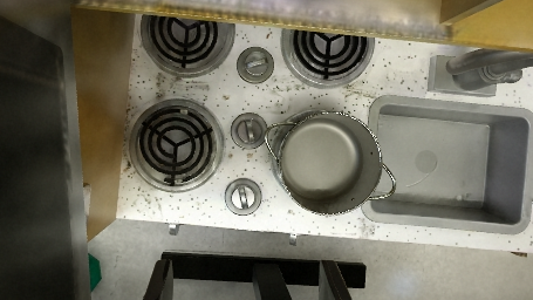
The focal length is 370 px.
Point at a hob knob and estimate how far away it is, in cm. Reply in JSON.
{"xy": [252, 130], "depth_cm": 51.6}
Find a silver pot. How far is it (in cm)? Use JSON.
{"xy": [323, 166], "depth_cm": 52.1}
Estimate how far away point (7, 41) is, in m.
0.192
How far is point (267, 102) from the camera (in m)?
0.538
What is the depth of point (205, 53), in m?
0.518
